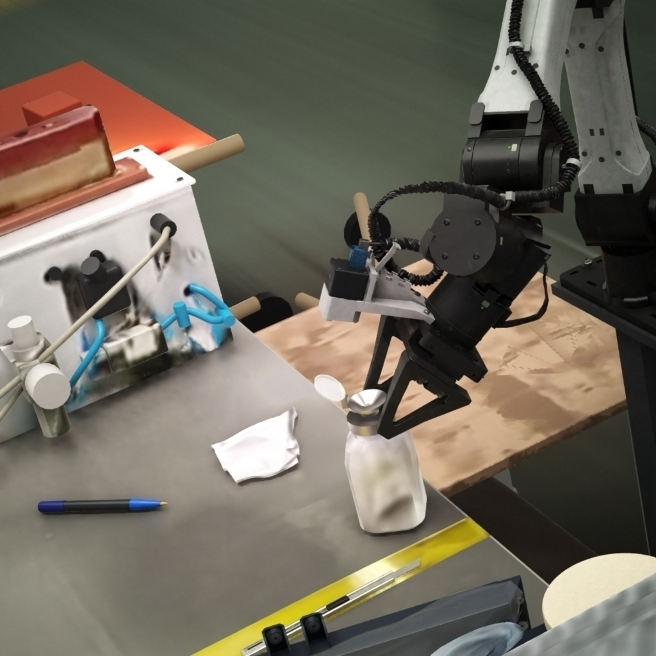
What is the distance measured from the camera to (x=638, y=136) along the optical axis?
156.4cm

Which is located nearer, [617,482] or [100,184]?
[100,184]

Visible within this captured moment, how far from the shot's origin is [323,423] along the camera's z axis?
1.599 metres

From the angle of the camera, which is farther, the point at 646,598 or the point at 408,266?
the point at 408,266

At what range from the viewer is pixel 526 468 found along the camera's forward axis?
8.682ft

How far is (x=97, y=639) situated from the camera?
1367mm

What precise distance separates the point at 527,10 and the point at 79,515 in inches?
24.87

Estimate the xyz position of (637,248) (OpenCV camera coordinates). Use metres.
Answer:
(0.310, -0.080, 1.620)

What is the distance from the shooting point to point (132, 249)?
1.701 meters

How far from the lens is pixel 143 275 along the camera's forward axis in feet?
5.632

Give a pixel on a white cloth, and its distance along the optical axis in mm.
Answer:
(248, 454), 1561 mm

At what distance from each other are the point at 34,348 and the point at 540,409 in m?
0.594

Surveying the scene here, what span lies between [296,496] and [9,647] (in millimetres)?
293

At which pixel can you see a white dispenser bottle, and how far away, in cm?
(393,503), 138.9 cm

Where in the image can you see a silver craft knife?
(368,587)

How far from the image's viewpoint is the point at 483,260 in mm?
1240

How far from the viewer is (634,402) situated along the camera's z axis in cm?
172.6

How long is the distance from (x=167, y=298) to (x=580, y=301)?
44.1 cm

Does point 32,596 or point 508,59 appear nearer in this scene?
point 508,59

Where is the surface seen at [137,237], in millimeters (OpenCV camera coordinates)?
(-201, -95, 1699)

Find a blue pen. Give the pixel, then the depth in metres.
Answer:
[72,505], 1.547 metres
